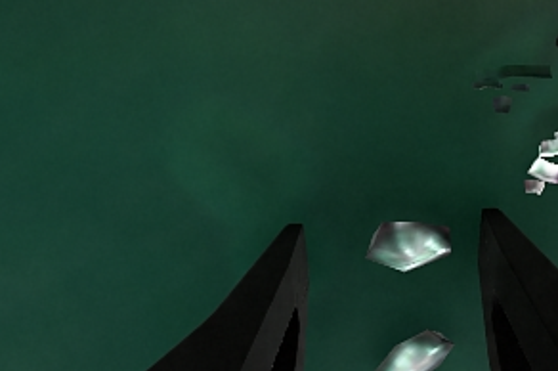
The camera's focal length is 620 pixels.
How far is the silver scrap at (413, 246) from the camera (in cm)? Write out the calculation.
True size ≈ 1.5 cm
Endpoints: (369, 246), (450, 246)
Size in pixels = 450 - 369 = 81 px
Depth = focal length × true size / size in pixels = 620 × 1.5 / 81 = 11.5 cm
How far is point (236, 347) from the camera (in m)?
0.07
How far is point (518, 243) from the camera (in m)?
0.10
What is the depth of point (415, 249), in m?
0.11
